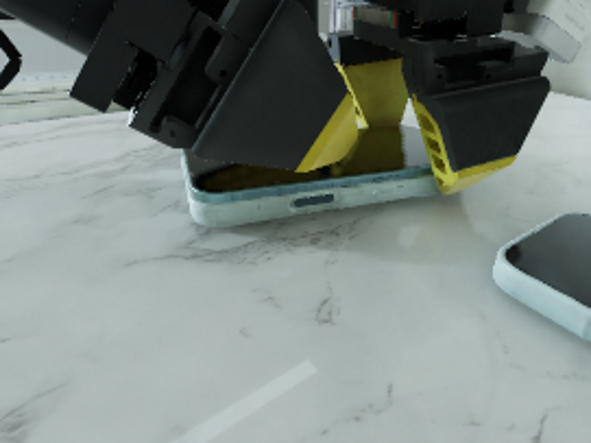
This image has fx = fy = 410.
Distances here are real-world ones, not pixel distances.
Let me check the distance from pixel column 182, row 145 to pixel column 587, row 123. About 380 millimetres
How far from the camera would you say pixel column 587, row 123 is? About 348 millimetres
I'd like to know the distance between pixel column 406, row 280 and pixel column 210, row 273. About 74 millimetres
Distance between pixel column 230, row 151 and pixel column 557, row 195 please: About 187 millimetres
